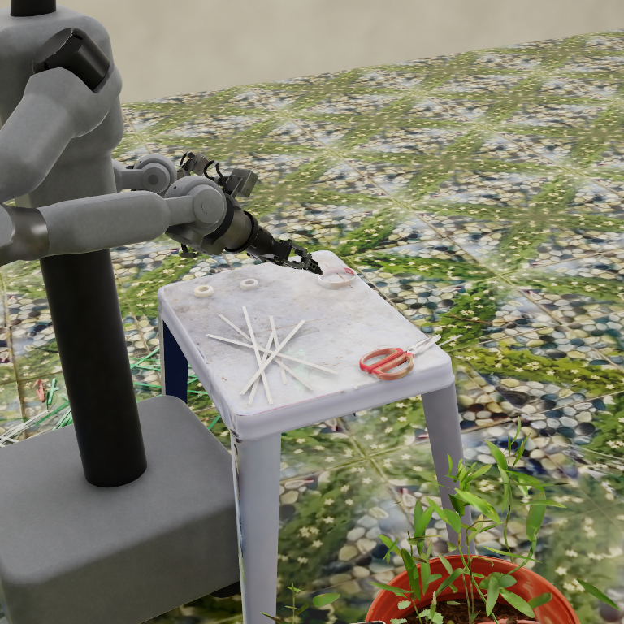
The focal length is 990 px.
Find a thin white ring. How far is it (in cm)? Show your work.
Location: (340, 270)
Edge pixels: (317, 277), (356, 277)
Span in the image = 356 − 317 = 39 px
Actual span ≈ 9.3 cm
Depth = focal length × actual span / span in the image = 990 × 9.3 / 39 = 236.1 cm
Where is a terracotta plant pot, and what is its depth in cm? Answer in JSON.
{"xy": [443, 594], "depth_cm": 174.0}
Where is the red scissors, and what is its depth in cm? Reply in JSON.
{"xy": [422, 345], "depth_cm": 194.0}
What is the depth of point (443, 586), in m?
1.487
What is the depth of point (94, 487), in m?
2.001
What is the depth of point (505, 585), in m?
1.485
